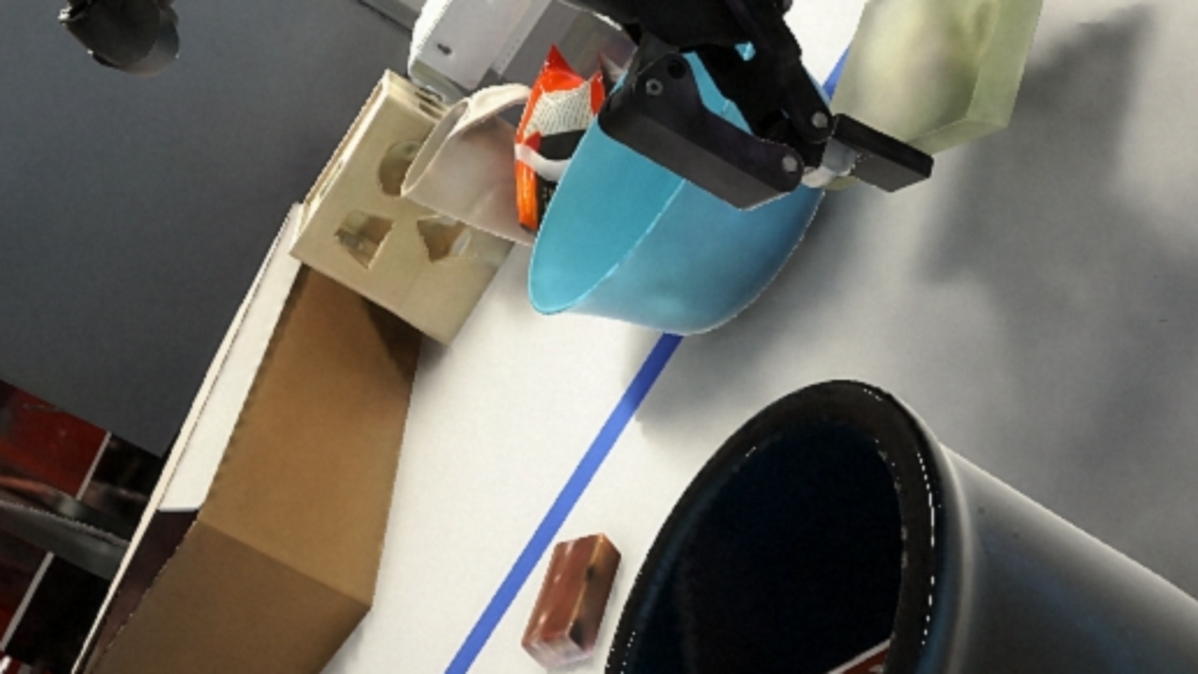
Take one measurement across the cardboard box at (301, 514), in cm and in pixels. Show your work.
True size ≈ 15.0 cm
Endpoints: (171, 456), (382, 551)
Size in pixels = √((382 − 171)² + (551 − 456)²) = 231 px
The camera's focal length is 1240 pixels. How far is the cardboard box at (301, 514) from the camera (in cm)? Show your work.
Depth = focal length × true size ÷ size in pixels = 1240 × 15.0 ÷ 231 = 80.5 cm
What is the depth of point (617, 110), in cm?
36.4
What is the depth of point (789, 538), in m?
0.279
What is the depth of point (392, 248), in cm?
92.3
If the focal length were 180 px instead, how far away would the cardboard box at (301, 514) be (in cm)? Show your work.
Depth = focal length × true size ÷ size in pixels = 180 × 15.0 ÷ 231 = 11.7 cm
